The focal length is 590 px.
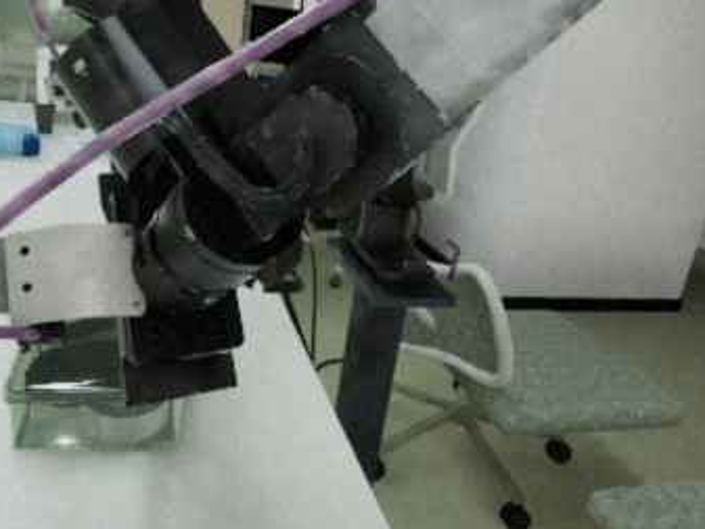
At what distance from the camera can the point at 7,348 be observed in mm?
502

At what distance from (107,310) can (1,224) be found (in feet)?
0.56

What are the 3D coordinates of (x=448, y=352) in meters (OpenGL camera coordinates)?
(0.182, -0.171, -1.250)

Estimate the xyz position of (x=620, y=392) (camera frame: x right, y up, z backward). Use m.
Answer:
(0.522, -0.247, -1.282)

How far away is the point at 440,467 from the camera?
1.66 m

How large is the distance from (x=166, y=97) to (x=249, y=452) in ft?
1.10

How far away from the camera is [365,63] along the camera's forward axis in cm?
20.2

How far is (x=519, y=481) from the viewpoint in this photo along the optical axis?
1.67m

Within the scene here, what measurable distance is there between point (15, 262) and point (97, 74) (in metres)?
0.12

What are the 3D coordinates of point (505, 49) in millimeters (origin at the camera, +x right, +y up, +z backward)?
(48, 71, -194)

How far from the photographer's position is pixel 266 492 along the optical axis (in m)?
0.41

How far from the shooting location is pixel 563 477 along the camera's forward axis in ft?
5.64

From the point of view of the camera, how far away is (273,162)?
0.675 feet

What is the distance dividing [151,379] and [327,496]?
0.504 feet

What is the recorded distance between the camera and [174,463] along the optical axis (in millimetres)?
413

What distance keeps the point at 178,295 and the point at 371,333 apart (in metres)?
0.54

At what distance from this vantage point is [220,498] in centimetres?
39.1
